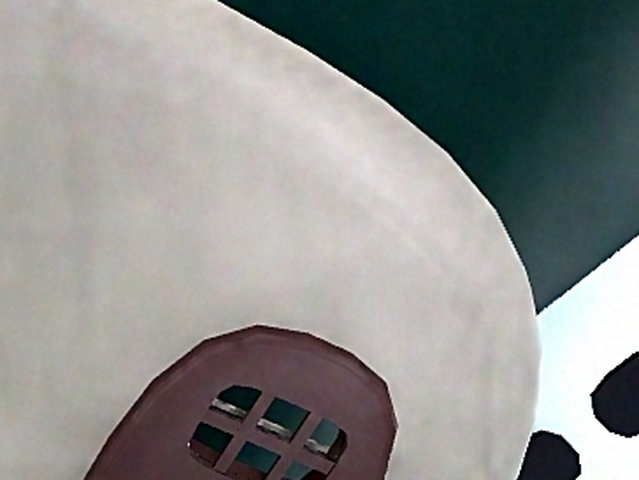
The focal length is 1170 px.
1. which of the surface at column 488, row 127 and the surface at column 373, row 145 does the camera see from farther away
surface at column 488, row 127
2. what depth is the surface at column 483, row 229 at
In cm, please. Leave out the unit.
10.1
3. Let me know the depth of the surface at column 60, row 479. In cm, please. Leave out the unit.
10.2
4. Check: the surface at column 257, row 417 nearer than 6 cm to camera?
No.
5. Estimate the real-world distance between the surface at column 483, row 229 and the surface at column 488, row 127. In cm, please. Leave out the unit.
7.5
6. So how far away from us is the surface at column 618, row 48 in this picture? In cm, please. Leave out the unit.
17.1
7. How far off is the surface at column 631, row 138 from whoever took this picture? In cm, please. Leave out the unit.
17.6
